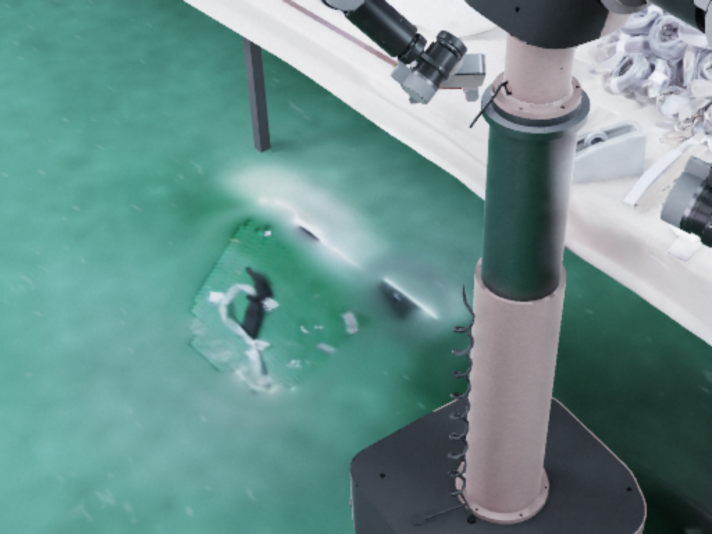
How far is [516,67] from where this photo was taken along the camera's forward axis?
65.56 inches

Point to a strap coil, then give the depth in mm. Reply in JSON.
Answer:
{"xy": [668, 53], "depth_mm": 2430}

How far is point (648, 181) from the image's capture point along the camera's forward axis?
224.4 cm

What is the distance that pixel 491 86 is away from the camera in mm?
1779

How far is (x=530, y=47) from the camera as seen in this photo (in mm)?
1630

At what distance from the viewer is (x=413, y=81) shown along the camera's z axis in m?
1.983

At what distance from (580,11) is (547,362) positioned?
747mm

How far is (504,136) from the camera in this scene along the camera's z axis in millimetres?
1732

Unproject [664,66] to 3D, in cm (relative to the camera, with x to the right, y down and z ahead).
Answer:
(65.5, -42.7, 243.4)

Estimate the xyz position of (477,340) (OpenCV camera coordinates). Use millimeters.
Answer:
(217, 130, 2043)

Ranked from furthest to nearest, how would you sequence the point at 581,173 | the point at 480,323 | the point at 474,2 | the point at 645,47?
the point at 645,47
the point at 581,173
the point at 480,323
the point at 474,2

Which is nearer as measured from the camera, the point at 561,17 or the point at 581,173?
the point at 561,17

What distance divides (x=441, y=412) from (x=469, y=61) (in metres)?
0.798

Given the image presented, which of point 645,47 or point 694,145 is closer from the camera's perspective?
point 694,145

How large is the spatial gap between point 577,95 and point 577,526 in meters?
0.978

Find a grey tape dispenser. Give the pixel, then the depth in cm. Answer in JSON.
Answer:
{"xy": [612, 159], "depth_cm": 225.5}

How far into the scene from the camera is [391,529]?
7.587 ft

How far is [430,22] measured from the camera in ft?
8.945

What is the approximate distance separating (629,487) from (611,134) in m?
0.727
